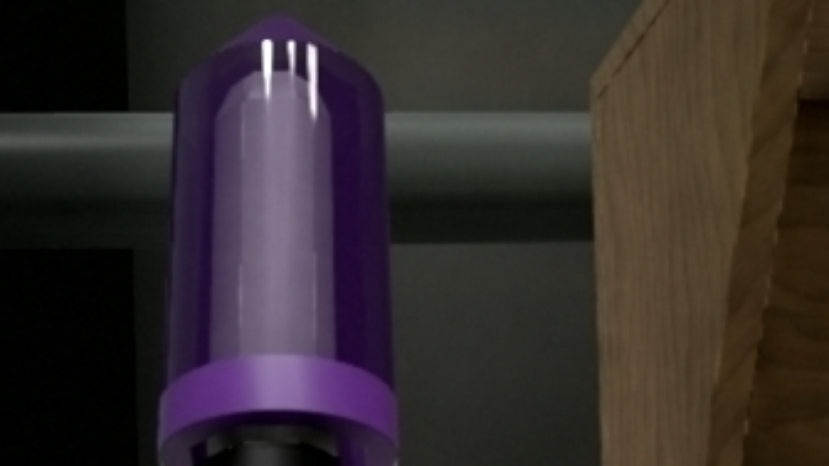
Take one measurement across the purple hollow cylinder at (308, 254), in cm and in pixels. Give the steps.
Physical span: about 2.8 cm
Edge pixels: (167, 252), (389, 256)
Span in pixels = sqrt((389 - 167)^2 + (256 - 252)^2) = 222 px
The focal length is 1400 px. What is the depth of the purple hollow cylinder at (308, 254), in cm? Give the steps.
Distance from the camera = focal length * physical span / span in pixels = 1400 * 2.8 / 222 = 17.7 cm
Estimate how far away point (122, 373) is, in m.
0.58
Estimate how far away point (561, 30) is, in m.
0.55
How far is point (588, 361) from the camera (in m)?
0.59
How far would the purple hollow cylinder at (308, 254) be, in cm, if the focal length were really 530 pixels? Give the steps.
Distance from the camera = focal length * physical span / span in pixels = 530 * 2.8 / 222 = 6.7 cm
